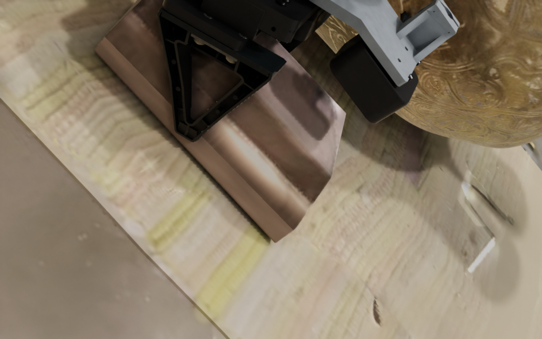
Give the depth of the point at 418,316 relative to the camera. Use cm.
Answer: 49.5cm
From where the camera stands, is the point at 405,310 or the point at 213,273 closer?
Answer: the point at 213,273
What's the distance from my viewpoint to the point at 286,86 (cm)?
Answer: 41.0cm
